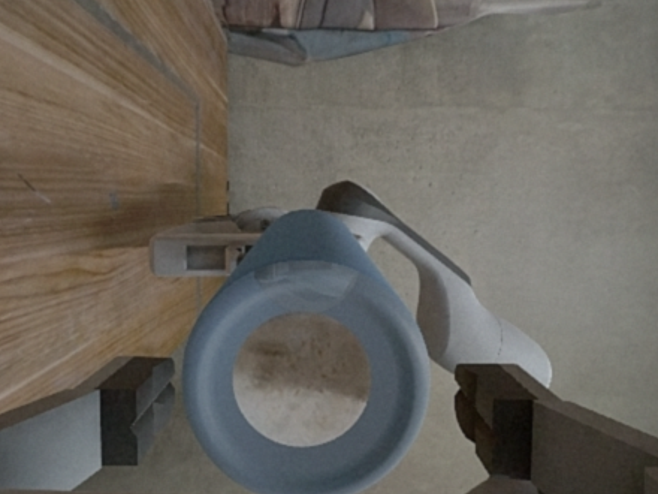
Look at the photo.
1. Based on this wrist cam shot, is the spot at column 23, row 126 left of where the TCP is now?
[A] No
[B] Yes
[B]
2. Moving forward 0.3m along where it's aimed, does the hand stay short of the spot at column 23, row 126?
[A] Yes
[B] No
[B]
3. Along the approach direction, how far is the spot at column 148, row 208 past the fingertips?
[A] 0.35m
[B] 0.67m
[A]
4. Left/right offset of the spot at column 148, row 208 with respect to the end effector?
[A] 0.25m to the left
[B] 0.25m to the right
[A]
